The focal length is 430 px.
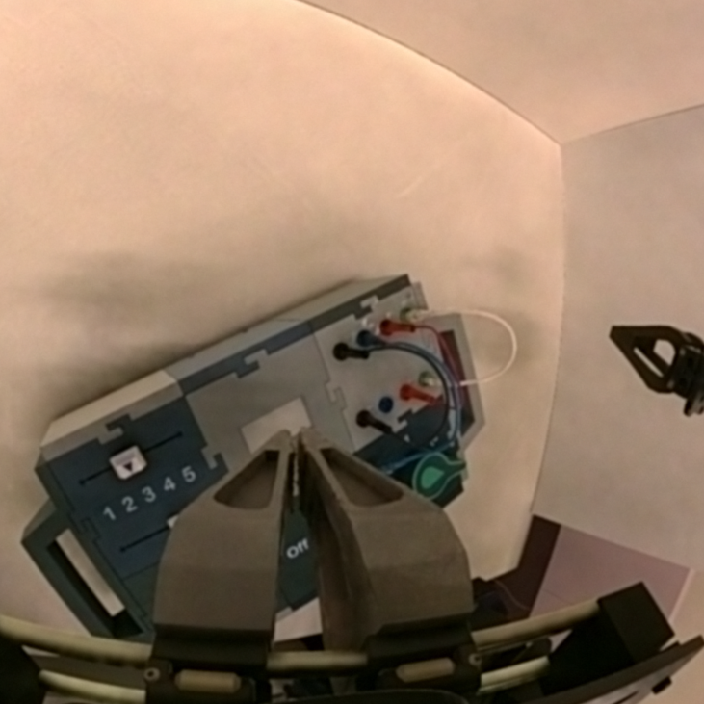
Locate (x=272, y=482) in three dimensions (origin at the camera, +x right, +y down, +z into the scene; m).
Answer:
(-0.019, 0.033, 0.103)

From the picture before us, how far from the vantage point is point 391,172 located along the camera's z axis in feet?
1.448

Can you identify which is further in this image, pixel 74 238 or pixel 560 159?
pixel 560 159

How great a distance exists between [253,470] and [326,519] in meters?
0.028

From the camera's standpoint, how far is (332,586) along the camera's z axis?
102 millimetres

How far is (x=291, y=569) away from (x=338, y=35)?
1.773 feet

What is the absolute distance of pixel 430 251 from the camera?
47.5cm

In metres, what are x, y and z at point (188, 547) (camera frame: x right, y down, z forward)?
(-0.027, 0.034, 0.065)

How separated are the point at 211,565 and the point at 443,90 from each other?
23.04 inches

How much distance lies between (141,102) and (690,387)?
49.4cm

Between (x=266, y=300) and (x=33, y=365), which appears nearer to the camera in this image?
(x=33, y=365)

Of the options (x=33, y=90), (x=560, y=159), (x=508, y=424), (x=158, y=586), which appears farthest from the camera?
(x=560, y=159)

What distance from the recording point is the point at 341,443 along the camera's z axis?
322 mm

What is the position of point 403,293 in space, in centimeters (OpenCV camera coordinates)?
(4.2, -4.7, 34.6)

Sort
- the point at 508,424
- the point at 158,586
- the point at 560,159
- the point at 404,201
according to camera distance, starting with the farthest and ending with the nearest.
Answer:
the point at 560,159 → the point at 508,424 → the point at 404,201 → the point at 158,586

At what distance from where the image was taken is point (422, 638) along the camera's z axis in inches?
2.42

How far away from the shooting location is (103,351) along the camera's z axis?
0.979 feet

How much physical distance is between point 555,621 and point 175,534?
75 millimetres

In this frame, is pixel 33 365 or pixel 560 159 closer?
pixel 33 365

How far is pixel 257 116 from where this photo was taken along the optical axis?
0.355 meters

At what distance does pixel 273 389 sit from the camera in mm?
289

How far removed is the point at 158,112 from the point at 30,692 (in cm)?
39.4

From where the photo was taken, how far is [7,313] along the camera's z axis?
25.3cm
